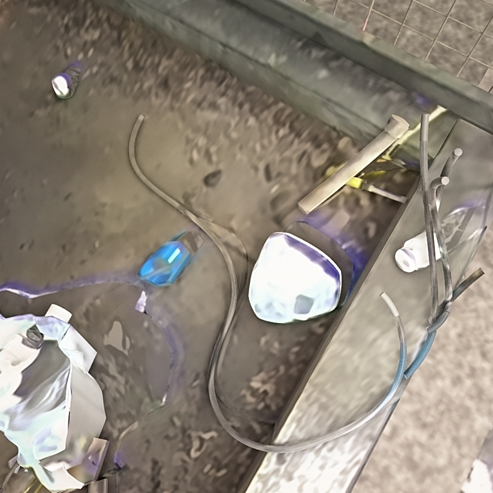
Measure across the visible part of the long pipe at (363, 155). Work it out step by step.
Physical size ≈ 20.9 cm
Edges: (303, 212), (403, 119)
Size in pixels = √((403 − 303)² + (212 − 119)²) = 137 px
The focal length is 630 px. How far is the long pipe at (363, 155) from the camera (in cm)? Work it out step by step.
Distance = focal length × physical size ÷ size in pixels = 630 × 20.9 ÷ 137 = 96.1 cm
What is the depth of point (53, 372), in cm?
91.1
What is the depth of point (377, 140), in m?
0.995
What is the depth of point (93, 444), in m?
0.863
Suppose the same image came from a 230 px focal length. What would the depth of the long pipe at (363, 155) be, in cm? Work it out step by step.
Distance = focal length × physical size ÷ size in pixels = 230 × 20.9 ÷ 137 = 35.1 cm
